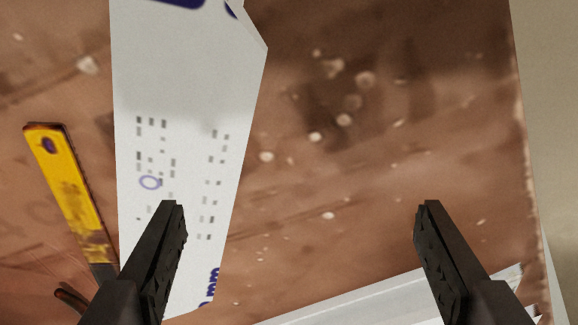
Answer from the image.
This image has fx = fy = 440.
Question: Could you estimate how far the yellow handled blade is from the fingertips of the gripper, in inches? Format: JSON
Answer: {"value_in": 7.0}

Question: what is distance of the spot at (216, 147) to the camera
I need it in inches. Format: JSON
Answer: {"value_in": 7.4}

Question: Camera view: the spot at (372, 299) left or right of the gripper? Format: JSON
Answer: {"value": "right"}

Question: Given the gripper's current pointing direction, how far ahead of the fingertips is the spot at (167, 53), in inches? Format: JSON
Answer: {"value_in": 1.7}

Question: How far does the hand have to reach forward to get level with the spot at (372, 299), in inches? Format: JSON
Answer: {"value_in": 4.6}

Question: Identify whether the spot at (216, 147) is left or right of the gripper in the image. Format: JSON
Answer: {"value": "left"}

